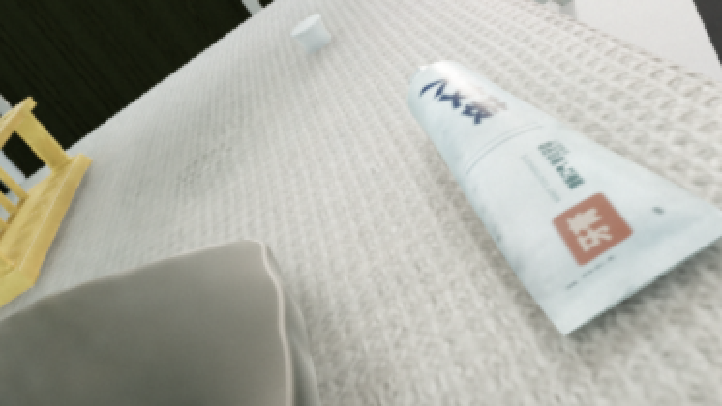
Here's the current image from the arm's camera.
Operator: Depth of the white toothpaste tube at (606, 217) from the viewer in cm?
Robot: Approx. 22.1 centimeters
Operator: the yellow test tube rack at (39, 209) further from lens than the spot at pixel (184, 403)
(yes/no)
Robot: Yes
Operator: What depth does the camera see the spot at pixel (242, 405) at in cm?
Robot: Approx. 12.3 centimeters
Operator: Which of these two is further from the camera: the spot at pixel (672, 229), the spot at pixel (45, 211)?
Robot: The spot at pixel (45, 211)
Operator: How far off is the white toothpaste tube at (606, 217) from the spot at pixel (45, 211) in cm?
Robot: Approx. 49.8 centimeters
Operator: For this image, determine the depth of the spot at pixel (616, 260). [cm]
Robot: Approx. 21.0 centimeters
